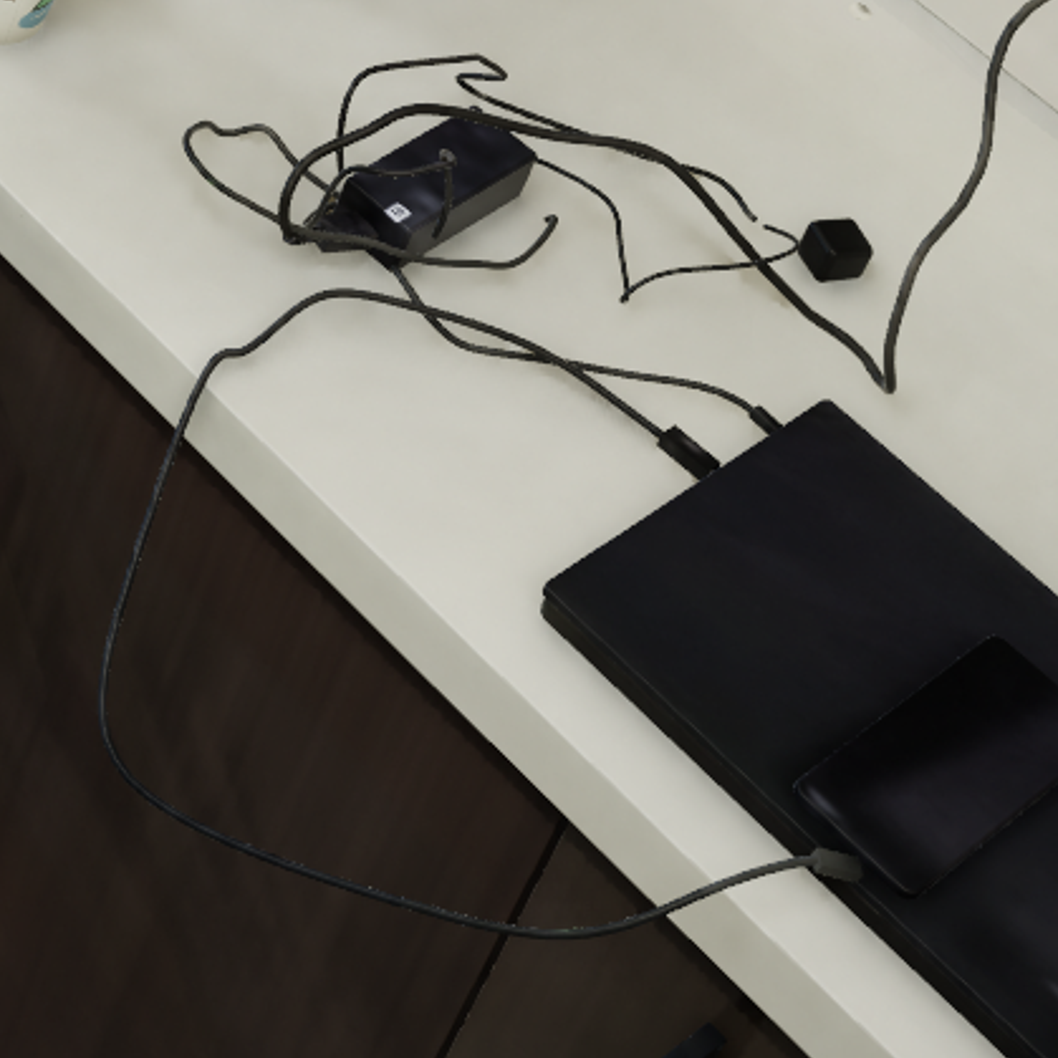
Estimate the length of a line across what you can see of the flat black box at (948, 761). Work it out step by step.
True span ~ 7.3 cm
Edges: (900, 702), (1002, 827)
Span in the image = sqrt((1002 - 900)**2 + (827 - 702)**2) = 161 px
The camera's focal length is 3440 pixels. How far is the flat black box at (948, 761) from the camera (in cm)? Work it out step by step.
Distance = focal length * true span / span in the image = 3440 * 7.3 / 161 = 156.0 cm
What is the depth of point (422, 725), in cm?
167.7
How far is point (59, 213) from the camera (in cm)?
175.8
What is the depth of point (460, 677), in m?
1.616
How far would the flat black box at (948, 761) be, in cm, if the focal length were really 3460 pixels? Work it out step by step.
Distance = focal length * true span / span in the image = 3460 * 7.3 / 161 = 156.9 cm
